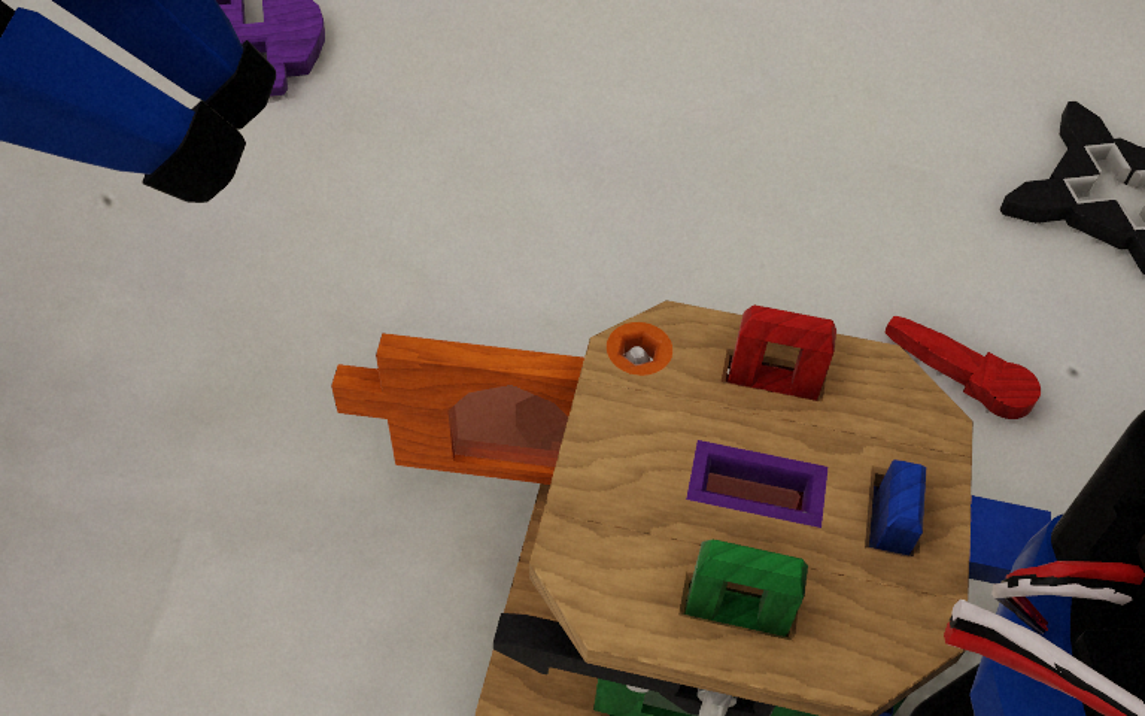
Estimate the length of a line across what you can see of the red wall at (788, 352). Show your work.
True span ~ 2.0 cm
Edge pixels: (736, 342), (830, 361)
Span in the image = sqrt((830 - 736)**2 + (361 - 342)**2) = 96 px
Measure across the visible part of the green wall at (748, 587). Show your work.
True span ~ 2.0 cm
Edge pixels: (693, 575), (802, 599)
Span in the image = sqrt((802 - 693)**2 + (599 - 575)**2) = 112 px
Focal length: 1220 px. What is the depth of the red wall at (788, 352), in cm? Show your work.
Distance from the camera = focal length * true span / span in the image = 1220 * 2.0 / 96 = 25.4 cm
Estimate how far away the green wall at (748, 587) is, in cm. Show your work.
Distance from the camera = focal length * true span / span in the image = 1220 * 2.0 / 112 = 21.8 cm
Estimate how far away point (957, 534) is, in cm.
24.9
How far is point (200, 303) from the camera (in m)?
0.389
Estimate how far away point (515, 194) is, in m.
0.423
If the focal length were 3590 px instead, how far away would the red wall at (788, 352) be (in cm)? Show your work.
Distance from the camera = focal length * true span / span in the image = 3590 * 2.0 / 96 = 74.8 cm
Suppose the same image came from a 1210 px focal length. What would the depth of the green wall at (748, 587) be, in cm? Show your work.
Distance from the camera = focal length * true span / span in the image = 1210 * 2.0 / 112 = 21.6 cm
